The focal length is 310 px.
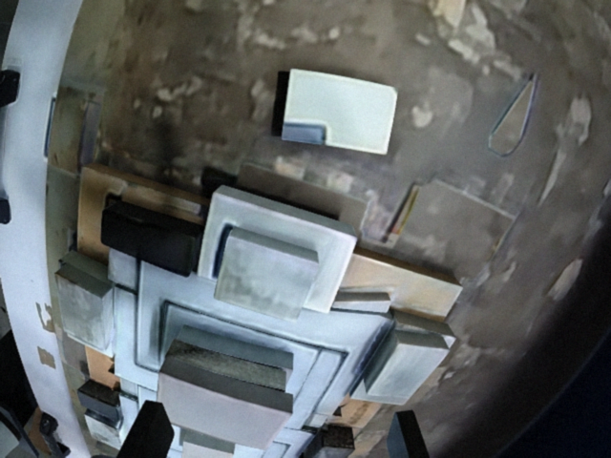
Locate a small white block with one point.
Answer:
(346,125)

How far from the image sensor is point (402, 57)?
16.8 cm

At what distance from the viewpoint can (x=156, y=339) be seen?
208 millimetres

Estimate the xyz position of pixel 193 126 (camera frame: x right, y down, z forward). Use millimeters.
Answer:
(-71, -65, 183)

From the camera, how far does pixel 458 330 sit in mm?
245

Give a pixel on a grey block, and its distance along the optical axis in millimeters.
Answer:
(197, 412), 166 millimeters

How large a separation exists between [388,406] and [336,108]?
0.285 m

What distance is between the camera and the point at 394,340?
7.55 inches

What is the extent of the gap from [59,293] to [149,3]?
207 millimetres

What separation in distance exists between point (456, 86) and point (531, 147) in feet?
0.256

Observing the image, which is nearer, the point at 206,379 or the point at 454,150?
the point at 206,379

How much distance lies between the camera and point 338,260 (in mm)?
179

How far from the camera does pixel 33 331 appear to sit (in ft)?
0.873

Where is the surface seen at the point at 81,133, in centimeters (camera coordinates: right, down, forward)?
(-16.3, -7.0, 18.1)

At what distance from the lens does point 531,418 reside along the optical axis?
32.0 cm

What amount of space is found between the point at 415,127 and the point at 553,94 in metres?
0.125

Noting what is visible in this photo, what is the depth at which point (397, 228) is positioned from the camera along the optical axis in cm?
20.9

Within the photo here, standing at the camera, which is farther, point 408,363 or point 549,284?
point 549,284

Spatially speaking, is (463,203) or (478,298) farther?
(478,298)
